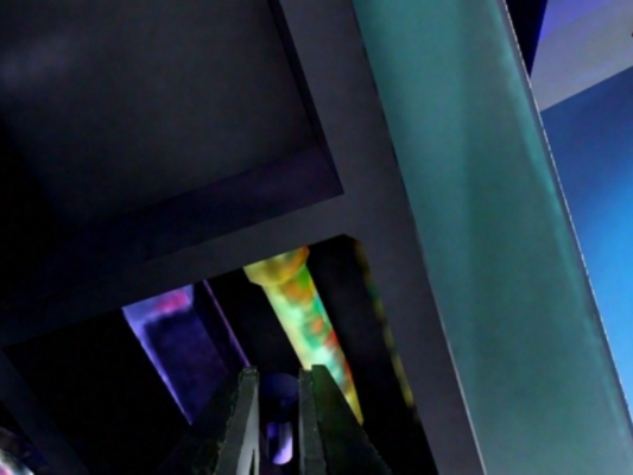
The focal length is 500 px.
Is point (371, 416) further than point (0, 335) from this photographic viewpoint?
Yes

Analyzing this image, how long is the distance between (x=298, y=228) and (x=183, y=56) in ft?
0.131

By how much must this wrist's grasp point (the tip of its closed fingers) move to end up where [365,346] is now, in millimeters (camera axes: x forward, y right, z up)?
(17, 18, 5)

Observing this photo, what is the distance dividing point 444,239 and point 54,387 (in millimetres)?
80

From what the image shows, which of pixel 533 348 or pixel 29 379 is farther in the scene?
pixel 533 348

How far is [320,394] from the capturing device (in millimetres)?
80

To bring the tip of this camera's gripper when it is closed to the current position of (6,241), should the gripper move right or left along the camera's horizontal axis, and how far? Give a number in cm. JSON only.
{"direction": "left", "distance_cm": 4.7}

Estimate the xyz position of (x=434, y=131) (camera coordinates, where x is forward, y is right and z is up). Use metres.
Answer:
(0.097, 0.023, 0.021)

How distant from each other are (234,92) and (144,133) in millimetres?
19

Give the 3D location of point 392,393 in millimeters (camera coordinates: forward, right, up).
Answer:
(118, 18, -37)

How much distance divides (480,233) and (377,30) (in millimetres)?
46

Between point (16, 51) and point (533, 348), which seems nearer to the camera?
point (16, 51)

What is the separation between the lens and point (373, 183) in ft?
0.230

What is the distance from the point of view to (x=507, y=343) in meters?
0.117

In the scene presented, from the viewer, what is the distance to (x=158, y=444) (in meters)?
0.112

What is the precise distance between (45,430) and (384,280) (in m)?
0.063

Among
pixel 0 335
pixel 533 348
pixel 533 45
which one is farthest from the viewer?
pixel 533 45

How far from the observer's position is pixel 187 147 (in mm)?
93

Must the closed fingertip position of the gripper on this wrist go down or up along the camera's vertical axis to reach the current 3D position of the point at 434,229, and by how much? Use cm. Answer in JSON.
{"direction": "up", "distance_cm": 3.2}

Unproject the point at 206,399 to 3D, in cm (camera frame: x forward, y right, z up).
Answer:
(9.9, -2.2, -3.3)

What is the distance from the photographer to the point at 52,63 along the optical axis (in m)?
0.086

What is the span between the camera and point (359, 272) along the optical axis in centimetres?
10.5

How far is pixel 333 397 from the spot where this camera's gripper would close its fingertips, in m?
0.019

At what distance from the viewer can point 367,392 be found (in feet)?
0.385

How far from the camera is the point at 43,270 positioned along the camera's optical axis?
0.085 metres

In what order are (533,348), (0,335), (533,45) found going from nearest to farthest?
(0,335)
(533,348)
(533,45)

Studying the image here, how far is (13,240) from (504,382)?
0.111 m
